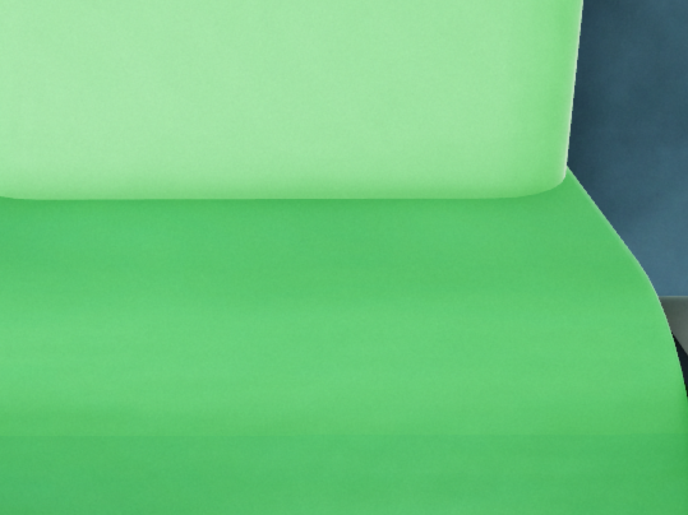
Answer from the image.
> Does the camera see the spot at (535, 195) at a greater distance than the spot at (89, 422)?
A) No
B) Yes
B
> Report the depth value at the spot at (382, 9).
A) 5.0 centimetres
B) 9.4 centimetres
B
> Estimate depth: the spot at (144, 43).
A) 9.4 centimetres
B) 20.6 centimetres
C) 2.0 centimetres
D) 4.3 centimetres
A
> Where along the depth axis is the spot at (582, 259), counting from the camera?
A) 8.9 centimetres
B) 3.6 centimetres
C) 5.7 centimetres
D) 2.3 centimetres
A
